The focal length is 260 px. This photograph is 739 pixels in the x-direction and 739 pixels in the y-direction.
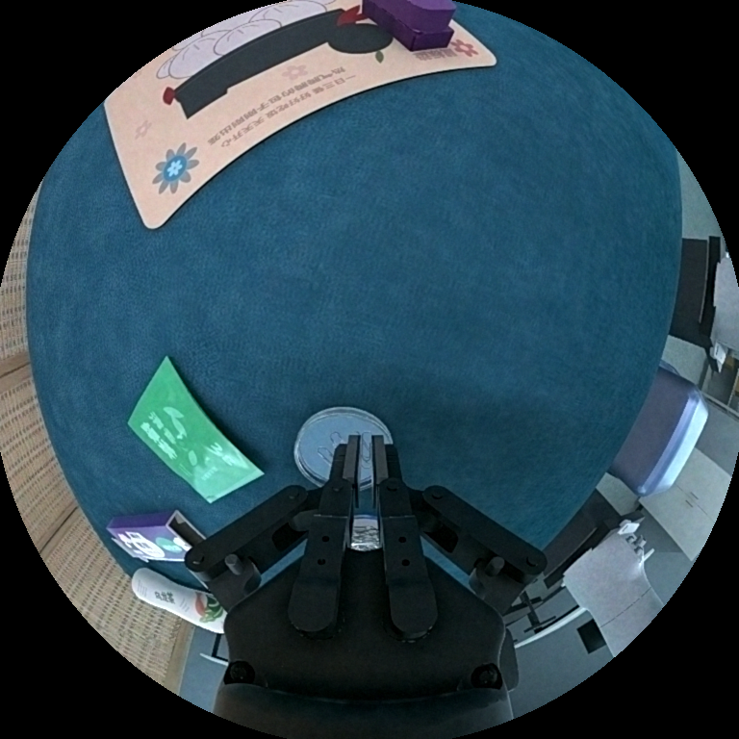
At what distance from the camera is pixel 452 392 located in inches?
5.79

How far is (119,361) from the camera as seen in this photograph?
12.8 centimetres

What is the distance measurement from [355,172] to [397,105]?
0.05 m

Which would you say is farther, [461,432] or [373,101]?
[461,432]

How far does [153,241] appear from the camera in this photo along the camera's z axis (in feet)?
0.35

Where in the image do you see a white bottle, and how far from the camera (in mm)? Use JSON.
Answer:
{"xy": [212, 615], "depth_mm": 202}

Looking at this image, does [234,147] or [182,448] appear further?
[182,448]

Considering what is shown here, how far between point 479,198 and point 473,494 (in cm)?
20.4

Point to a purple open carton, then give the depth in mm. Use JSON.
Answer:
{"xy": [159, 539], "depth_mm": 165}

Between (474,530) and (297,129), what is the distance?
20.1cm

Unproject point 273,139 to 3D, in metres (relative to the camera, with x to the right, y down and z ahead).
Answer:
(-0.051, -0.123, 0.094)

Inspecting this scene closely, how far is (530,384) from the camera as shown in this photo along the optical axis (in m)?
0.15

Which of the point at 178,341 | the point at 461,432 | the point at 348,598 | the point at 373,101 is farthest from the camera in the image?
the point at 461,432

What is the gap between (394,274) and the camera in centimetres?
12.4

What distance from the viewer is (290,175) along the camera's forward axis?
0.10m

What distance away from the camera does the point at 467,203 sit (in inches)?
4.41

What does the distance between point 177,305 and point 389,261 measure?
0.404 ft

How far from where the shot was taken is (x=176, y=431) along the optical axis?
0.463 ft

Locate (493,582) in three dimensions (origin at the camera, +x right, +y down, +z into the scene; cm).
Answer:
(4.2, 7.2, 6.0)

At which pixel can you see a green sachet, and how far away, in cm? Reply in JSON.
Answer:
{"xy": [176, 427], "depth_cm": 14.0}
